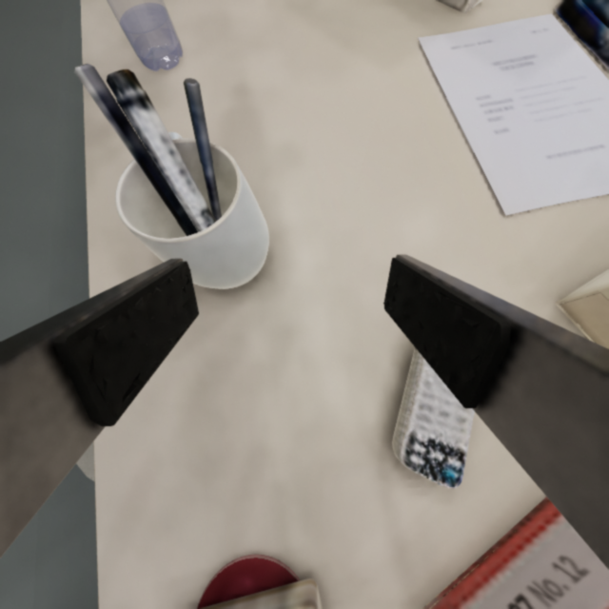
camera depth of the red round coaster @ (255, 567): 17.8 cm.
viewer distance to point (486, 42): 32.4 cm.
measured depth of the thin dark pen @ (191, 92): 13.0 cm.
